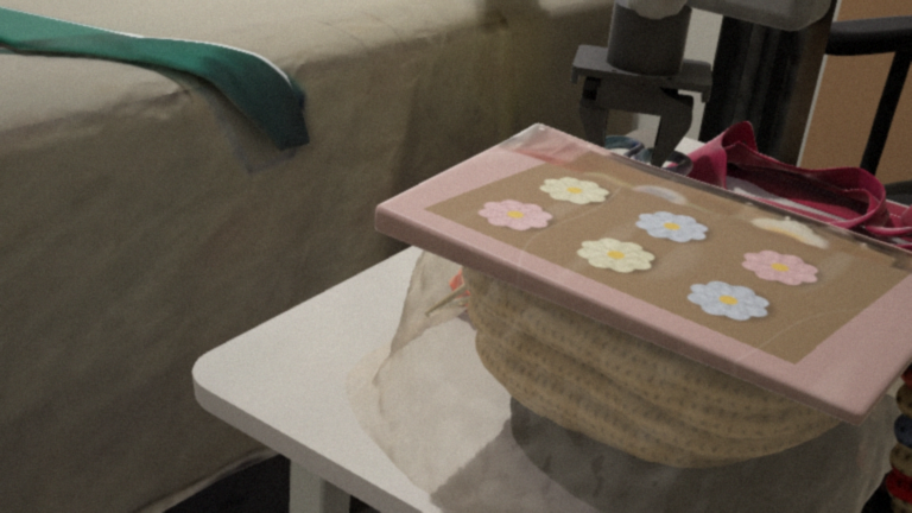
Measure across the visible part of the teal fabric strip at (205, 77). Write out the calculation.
True span ≈ 27.5 cm
Endpoints: (41, 14), (303, 116)
Apparent span = √((303 − 41)² + (116 − 14)²) = 281 px
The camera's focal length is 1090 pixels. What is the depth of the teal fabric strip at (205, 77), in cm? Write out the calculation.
Depth = focal length × true span / apparent span = 1090 × 27.5 / 281 = 106.7 cm
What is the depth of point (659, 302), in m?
0.481
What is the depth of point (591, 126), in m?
0.821
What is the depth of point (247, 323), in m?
1.199
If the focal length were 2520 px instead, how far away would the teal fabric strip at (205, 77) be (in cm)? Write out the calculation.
Depth = focal length × true span / apparent span = 2520 × 27.5 / 281 = 246.6 cm
